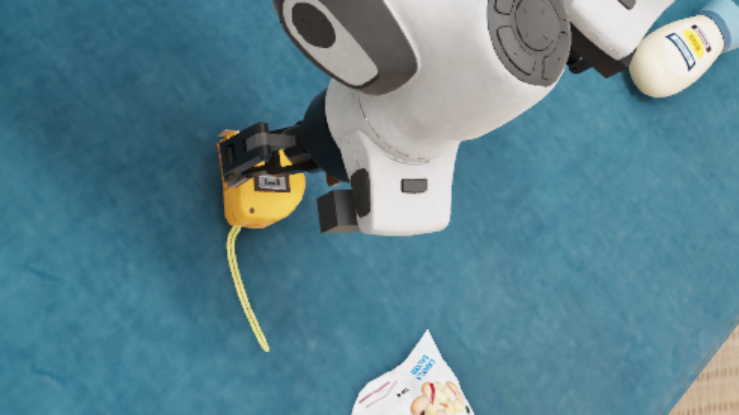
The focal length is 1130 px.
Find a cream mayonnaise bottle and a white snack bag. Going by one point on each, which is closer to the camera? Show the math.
Cream mayonnaise bottle: pixel (656, 59), depth ~ 118.0 cm
White snack bag: pixel (434, 394), depth ~ 98.0 cm
Depths: 98.0 < 118.0
Closer: white snack bag
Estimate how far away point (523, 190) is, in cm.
111.8
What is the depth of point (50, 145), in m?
0.899
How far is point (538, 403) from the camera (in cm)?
107.7
